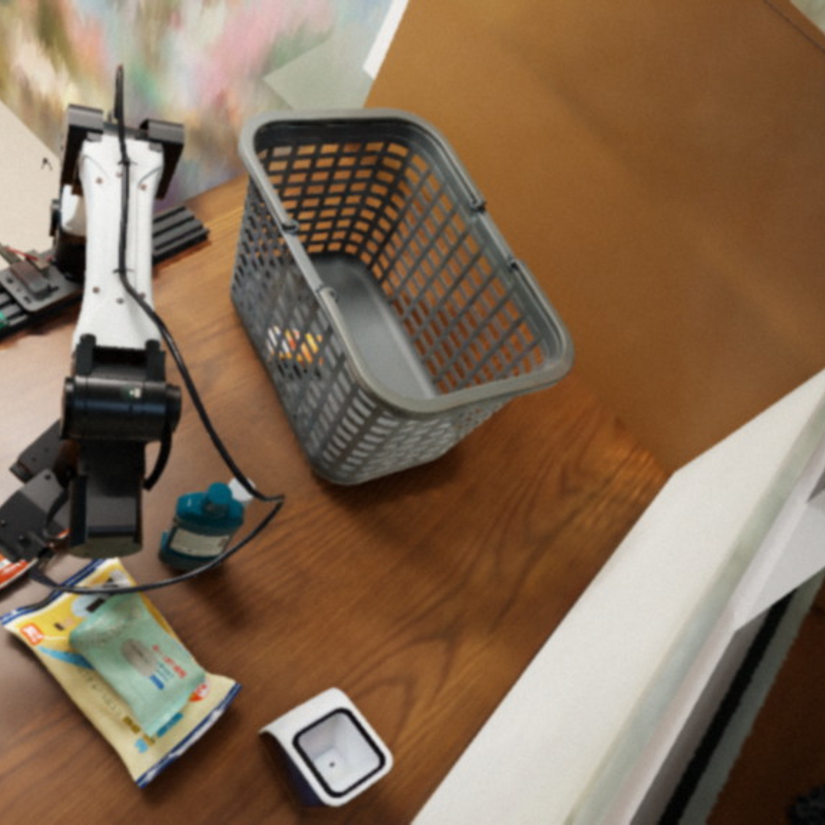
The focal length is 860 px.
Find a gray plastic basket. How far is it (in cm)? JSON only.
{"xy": [347, 437], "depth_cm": 113.9}
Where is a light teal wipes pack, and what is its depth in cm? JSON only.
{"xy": [152, 695], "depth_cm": 84.5}
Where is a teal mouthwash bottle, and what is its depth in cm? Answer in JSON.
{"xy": [209, 529], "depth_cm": 89.3}
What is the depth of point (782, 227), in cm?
109.4
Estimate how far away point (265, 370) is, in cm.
114.8
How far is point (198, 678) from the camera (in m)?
0.884
